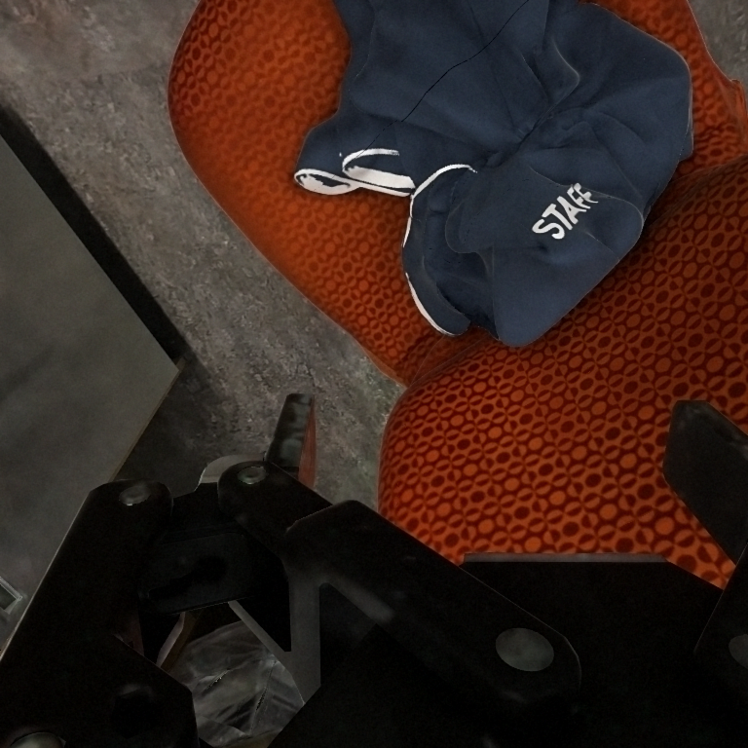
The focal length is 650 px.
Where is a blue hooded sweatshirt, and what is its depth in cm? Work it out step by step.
Position in the image: (468, 93)
Edge pixels: (317, 124), (656, 199)
Size in the image = sqrt((656 - 317)**2 + (199 - 124)**2) = 347 px
Actual size ~ 33.9 cm
Distance = focal length * actual size / size in the image = 650 * 33.9 / 347 = 63.5 cm
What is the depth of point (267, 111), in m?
0.70
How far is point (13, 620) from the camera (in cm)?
78.0
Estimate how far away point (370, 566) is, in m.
0.08
